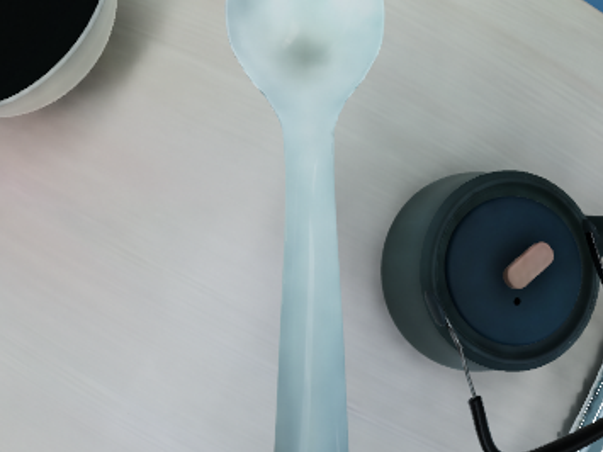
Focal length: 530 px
[request] What's the 3D distance the point at (x=316, y=257) to the dark teapot located at (x=420, y=277)?
[reply] 128 mm
[request] What's the 3D distance the point at (x=508, y=260) to the point at (x=422, y=271)?
[reply] 35 mm
[request] What's the 3D distance the point at (x=282, y=410) to the point at (x=525, y=327)?
[reply] 151 mm
[request] What's the 3D distance the point at (x=415, y=242) to the point at (x=349, y=58)?
[reply] 121 mm
[request] Depth reading at the point at (x=282, y=410)?
[reply] 74 mm
